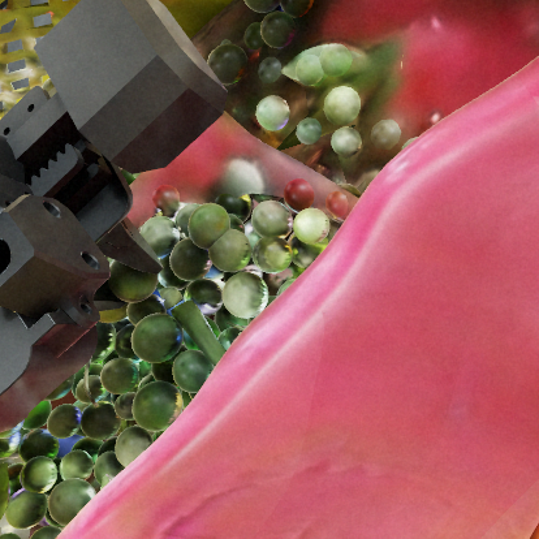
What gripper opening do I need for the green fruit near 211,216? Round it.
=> 2 cm.
